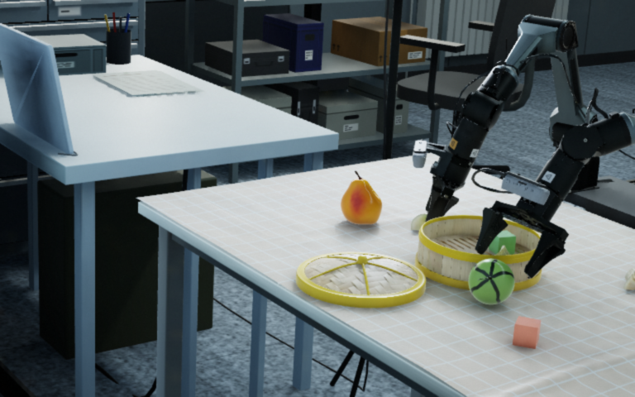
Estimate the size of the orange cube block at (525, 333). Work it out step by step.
Real size ≈ 4.7 cm
Endpoints: (523, 347), (529, 317)
Size in the image = sqrt((529 - 523)^2 + (347 - 317)^2) = 31 px
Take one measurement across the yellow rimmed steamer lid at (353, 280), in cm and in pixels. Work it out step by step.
Real size ≈ 21.8 cm
Endpoints: (296, 280), (425, 280)
Size in the image = 425 - 296 = 129 px
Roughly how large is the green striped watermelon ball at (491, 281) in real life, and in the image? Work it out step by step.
Real size ≈ 7.4 cm
Endpoints: (469, 281), (515, 281)
Size in the image = 515 - 469 = 46 px
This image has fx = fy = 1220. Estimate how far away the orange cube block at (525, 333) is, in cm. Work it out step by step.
Depth = focal length * real size / size in the image = 1220 * 4.7 / 31 = 185.0 cm
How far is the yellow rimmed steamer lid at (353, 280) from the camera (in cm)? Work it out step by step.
Depth = focal length * real size / size in the image = 1220 * 21.8 / 129 = 206.2 cm
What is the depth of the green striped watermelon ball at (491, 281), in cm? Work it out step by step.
Depth = focal length * real size / size in the image = 1220 * 7.4 / 46 = 196.3 cm
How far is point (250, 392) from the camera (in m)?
3.28
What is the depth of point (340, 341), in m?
1.98
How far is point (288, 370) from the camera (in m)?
3.46
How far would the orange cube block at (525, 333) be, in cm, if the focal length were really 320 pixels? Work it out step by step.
Depth = focal length * real size / size in the image = 320 * 4.7 / 31 = 48.5 cm
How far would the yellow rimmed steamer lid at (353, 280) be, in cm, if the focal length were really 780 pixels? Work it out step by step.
Depth = focal length * real size / size in the image = 780 * 21.8 / 129 = 131.8 cm
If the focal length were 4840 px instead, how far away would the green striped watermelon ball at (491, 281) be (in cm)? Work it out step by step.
Depth = focal length * real size / size in the image = 4840 * 7.4 / 46 = 778.6 cm
